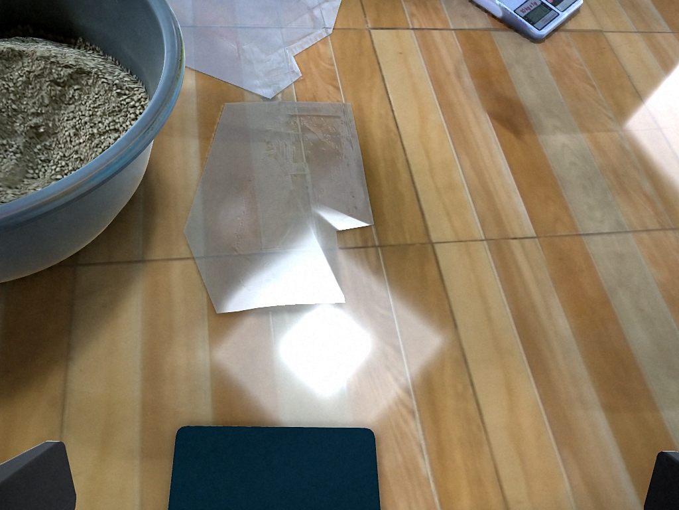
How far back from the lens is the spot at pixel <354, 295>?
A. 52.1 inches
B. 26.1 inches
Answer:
B
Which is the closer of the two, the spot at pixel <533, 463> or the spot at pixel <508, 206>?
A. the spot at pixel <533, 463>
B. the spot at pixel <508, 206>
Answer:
A
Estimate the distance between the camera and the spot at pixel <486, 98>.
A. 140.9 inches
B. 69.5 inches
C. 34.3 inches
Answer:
C
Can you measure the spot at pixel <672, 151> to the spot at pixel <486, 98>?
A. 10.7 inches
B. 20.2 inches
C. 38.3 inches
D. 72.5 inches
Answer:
A
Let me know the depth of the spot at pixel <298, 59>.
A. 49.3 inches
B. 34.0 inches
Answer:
B
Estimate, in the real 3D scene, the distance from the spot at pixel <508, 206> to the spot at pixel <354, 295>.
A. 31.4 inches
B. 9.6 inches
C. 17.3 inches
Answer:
B
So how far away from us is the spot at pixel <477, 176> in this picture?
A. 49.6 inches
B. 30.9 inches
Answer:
B
